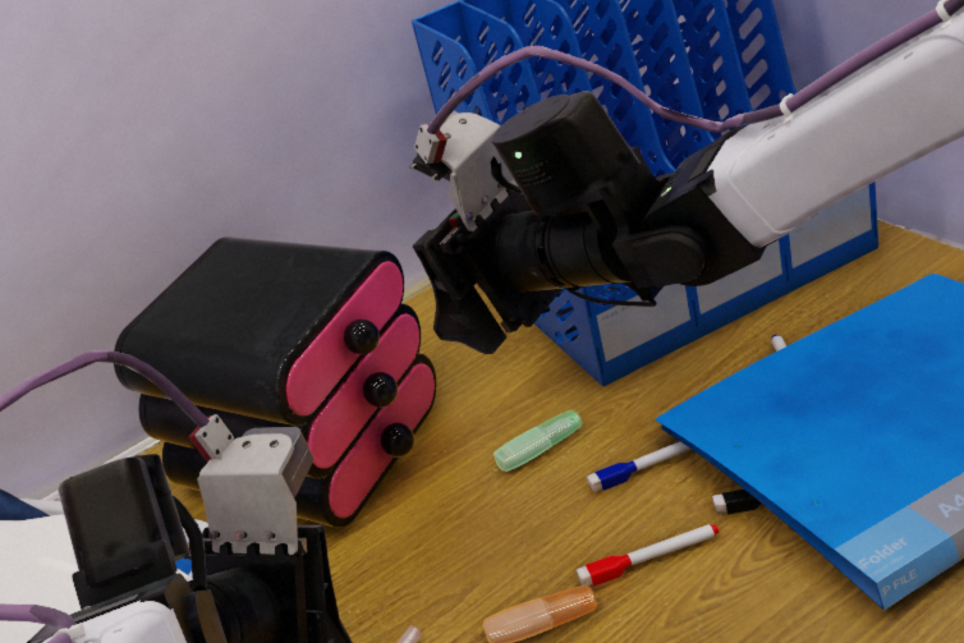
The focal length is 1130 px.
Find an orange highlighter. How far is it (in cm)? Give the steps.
Pixel: (513, 621)
Endpoints: (485, 634), (547, 612)
Size in pixels = √((547 - 485)² + (634 - 612)²) = 66 px
Real size ≈ 4.8 cm
Depth = focal length · real size / size in pixels = 1130 · 4.8 / 66 = 82.2 cm
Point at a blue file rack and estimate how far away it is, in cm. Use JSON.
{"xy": [517, 3], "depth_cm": 112.1}
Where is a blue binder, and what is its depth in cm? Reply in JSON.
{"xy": [889, 432], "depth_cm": 86.6}
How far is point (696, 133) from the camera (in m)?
1.213
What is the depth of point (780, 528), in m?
0.850
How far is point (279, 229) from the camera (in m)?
1.194
